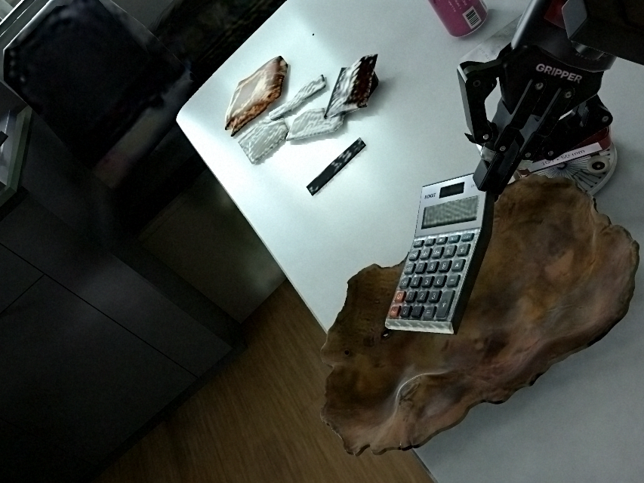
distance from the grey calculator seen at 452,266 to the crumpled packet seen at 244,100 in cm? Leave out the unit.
84.3
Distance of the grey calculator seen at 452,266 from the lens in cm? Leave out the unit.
54.8
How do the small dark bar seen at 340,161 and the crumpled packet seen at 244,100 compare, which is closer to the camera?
small dark bar
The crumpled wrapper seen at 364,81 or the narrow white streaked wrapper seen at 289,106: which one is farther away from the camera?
narrow white streaked wrapper
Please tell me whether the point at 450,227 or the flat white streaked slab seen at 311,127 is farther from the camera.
flat white streaked slab seen at 311,127
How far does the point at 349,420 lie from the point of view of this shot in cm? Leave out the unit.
60.3
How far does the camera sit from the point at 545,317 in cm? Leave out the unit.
56.8
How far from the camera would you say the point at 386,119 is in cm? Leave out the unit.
96.3
